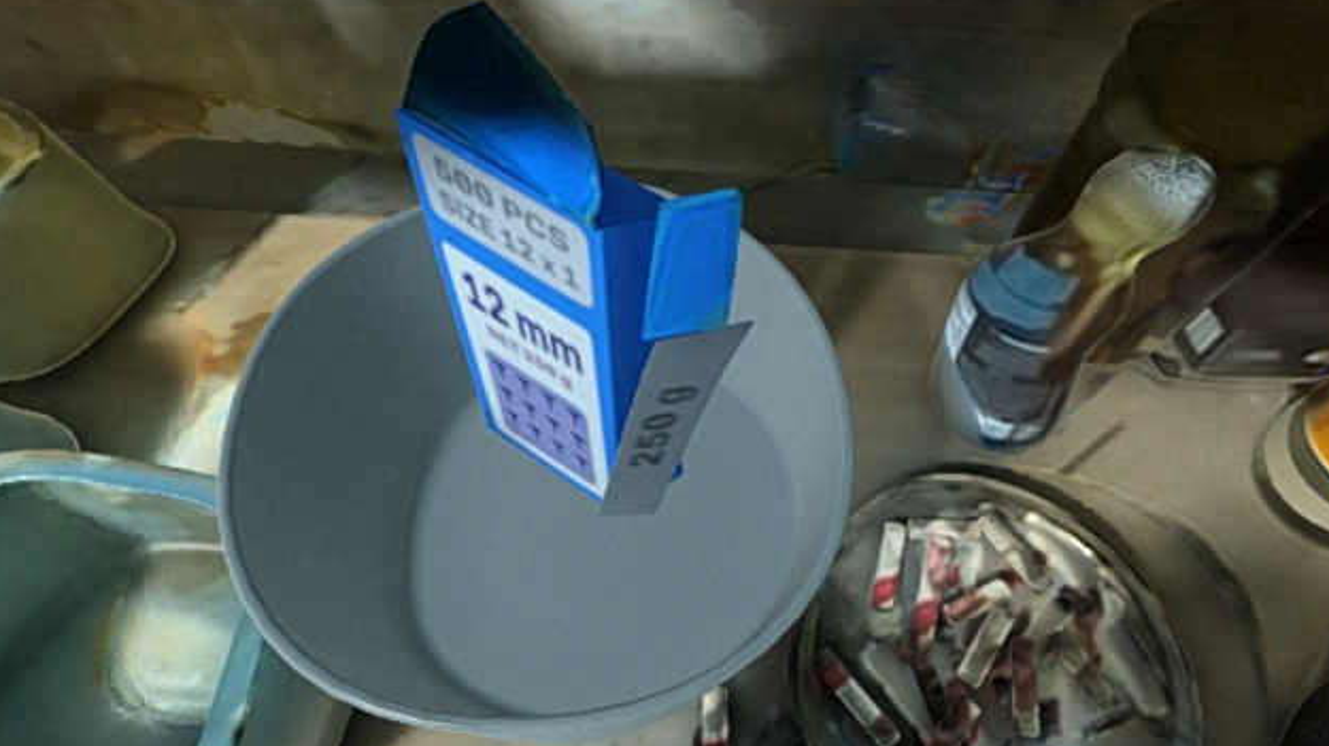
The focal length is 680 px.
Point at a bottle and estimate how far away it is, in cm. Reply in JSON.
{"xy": [1079, 275], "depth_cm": 18.6}
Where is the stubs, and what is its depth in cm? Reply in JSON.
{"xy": [962, 717], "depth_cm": 19.6}
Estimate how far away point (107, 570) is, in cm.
20.7
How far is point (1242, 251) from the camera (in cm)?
20.7
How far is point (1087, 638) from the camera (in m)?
0.21
